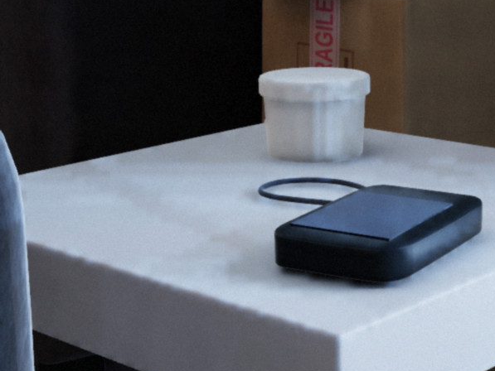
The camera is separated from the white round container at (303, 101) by 772 mm.
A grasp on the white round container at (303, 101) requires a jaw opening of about 64 mm.
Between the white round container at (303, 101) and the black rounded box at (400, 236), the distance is 241 mm.
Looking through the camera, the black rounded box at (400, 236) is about 549 mm away.
